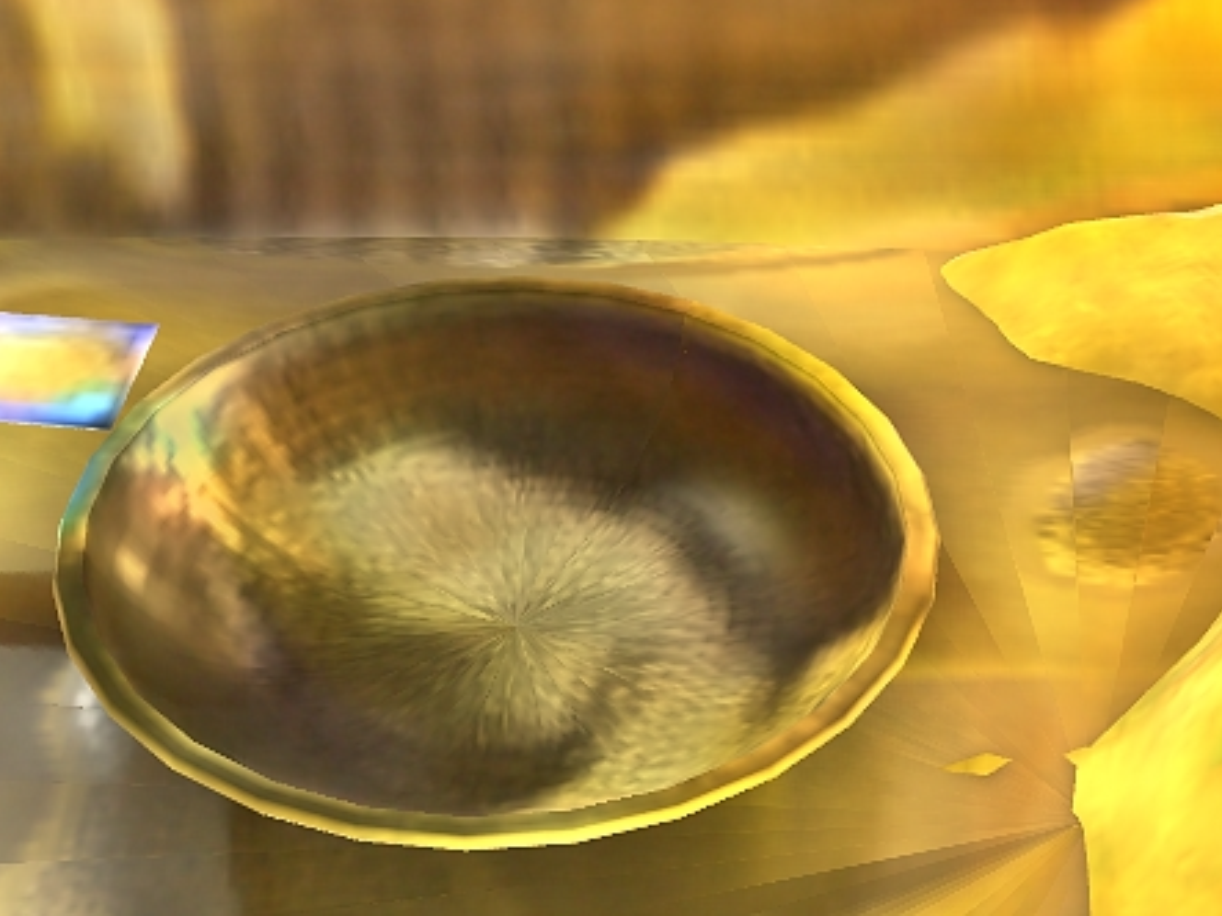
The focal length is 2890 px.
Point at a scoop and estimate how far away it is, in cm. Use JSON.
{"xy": [616, 503], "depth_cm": 21.8}
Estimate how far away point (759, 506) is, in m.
0.213
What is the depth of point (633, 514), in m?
0.216
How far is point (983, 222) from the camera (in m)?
0.241
